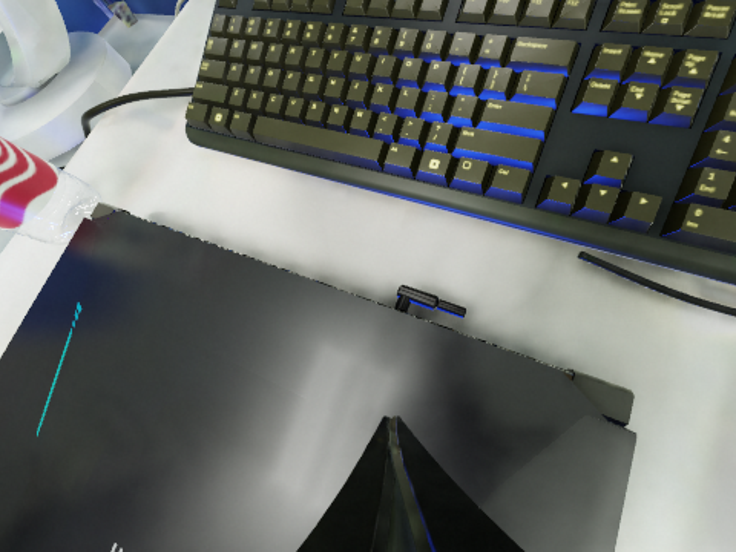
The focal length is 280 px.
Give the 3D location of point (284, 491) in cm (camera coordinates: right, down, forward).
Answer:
(-3.9, 10.1, 13.4)

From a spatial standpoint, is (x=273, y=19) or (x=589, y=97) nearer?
(x=589, y=97)

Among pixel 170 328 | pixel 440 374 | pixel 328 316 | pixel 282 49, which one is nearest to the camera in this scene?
pixel 440 374

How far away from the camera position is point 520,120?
164 mm

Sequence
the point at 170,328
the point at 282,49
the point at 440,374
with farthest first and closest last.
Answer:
the point at 282,49
the point at 170,328
the point at 440,374

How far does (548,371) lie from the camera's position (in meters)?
0.121

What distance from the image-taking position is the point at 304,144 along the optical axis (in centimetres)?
21.2

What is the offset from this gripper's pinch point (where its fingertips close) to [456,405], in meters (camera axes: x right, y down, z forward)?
(0.034, 0.010, 0.038)

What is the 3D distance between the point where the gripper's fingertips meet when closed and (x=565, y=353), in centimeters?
12.1

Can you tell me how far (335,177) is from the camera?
0.703ft

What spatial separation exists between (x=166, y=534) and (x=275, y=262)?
0.157 metres

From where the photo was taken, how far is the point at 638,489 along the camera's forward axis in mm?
128

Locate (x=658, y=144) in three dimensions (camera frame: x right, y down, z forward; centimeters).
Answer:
(15.7, -7.0, 14.6)

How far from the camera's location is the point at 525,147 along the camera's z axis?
0.163m

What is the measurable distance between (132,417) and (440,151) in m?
0.242

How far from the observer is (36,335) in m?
0.203

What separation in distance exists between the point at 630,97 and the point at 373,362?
0.196 meters

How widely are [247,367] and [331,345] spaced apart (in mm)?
48

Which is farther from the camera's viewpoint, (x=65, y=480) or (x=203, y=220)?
(x=203, y=220)

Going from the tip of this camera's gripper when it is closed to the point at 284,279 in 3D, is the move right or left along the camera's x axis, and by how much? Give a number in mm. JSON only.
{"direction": "left", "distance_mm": 53}

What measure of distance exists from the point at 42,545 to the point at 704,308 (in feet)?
1.238

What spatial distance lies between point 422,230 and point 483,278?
52 millimetres

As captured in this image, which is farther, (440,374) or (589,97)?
(589,97)

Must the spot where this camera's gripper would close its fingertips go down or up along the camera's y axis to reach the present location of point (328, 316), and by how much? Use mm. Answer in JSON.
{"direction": "up", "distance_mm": 27}

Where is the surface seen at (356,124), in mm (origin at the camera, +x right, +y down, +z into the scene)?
(-7, -106, 199)

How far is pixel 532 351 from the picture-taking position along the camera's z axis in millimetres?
156

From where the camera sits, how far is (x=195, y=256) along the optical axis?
0.185m
